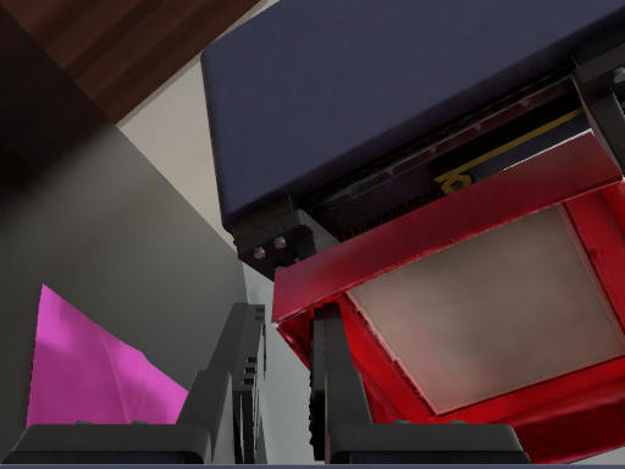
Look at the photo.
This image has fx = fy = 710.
what depth is point [282, 183] at
A rough figure will do.
approximately 23 cm

Give the depth of point [457, 261] relative to the camera. A rough figure will do.
approximately 17 cm

Depth of point [623, 152] from the viewer? A rough figure will do.
approximately 18 cm

Let me know the depth of point [519, 165]. A rough figure will do.
approximately 15 cm

Distance of point [551, 435] from the lens? A rough figure will do.
approximately 19 cm

Estimate depth: point [109, 139]. A rough figure will do.
approximately 84 cm

From where this photo was taken, how far away is point [391, 98]? A rough figure will do.
approximately 22 cm

Based on this photo, what's the distance between point [282, 183] and point [109, 139]? A rough figure will do.
approximately 66 cm

